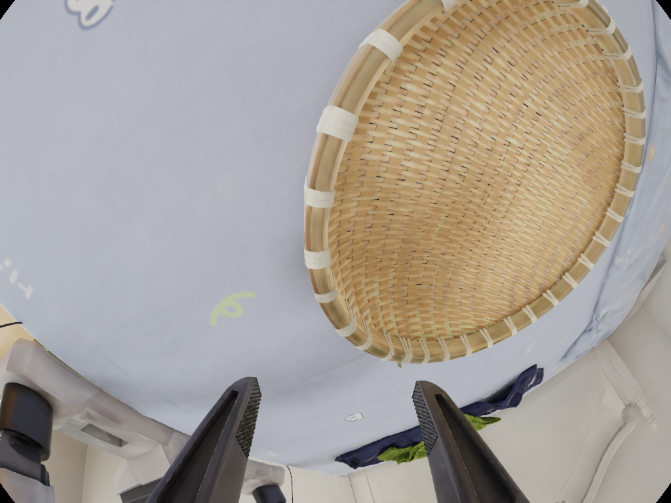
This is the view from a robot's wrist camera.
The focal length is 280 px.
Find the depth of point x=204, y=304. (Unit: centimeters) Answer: Around 21.3 cm.
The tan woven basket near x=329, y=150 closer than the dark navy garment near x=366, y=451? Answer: Yes.
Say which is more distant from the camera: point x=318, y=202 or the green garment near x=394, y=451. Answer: The green garment near x=394, y=451.
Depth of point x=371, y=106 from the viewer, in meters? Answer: Around 0.134 m.
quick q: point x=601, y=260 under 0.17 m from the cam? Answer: No.
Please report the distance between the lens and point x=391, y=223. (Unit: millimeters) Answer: Around 201 mm.
